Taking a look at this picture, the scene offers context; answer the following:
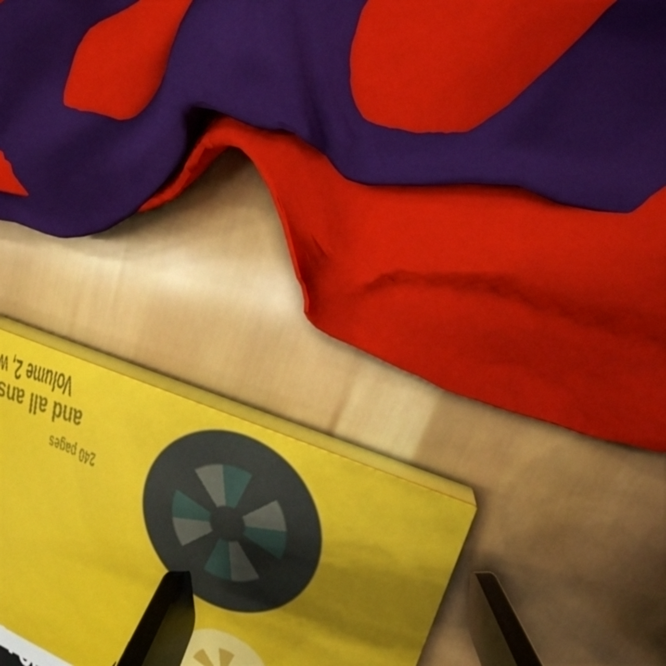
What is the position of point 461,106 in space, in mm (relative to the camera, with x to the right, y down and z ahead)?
(28, -49, 81)

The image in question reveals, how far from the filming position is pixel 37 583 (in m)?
0.152

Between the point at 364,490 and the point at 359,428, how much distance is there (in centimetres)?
1.9

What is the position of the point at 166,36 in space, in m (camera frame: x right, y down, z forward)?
(-0.040, -0.071, 0.090)

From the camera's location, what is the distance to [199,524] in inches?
5.09

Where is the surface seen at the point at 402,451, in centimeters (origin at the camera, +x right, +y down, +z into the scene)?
(2.2, 3.8, 12.0)

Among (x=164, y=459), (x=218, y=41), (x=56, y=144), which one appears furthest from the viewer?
(x=164, y=459)

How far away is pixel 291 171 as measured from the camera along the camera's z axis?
91 millimetres

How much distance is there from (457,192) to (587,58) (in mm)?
33

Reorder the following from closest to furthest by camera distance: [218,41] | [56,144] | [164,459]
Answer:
1. [218,41]
2. [56,144]
3. [164,459]

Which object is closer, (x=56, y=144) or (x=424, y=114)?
(x=424, y=114)

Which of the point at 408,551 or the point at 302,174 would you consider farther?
the point at 408,551

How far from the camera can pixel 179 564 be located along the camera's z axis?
13.4 cm

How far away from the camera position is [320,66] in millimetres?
85

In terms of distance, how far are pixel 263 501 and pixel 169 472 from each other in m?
0.035

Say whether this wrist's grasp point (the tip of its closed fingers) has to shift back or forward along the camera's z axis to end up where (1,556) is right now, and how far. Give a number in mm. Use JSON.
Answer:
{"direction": "forward", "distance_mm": 25}

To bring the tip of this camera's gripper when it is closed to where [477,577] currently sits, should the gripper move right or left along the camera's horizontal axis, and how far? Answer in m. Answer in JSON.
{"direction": "right", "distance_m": 0.043}

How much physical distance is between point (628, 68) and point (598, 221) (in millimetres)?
28

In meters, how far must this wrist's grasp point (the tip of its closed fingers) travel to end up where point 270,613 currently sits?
0.027

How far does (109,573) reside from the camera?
0.142 metres

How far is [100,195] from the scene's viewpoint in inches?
4.32

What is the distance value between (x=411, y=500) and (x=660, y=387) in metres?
0.069

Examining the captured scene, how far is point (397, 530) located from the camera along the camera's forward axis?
0.371ft

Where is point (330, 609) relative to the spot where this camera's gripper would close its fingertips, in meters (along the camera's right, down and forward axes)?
(0.000, 0.012, -0.007)

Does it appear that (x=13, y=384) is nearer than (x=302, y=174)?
No

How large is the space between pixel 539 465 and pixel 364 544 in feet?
0.189

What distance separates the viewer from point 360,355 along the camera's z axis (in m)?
0.118
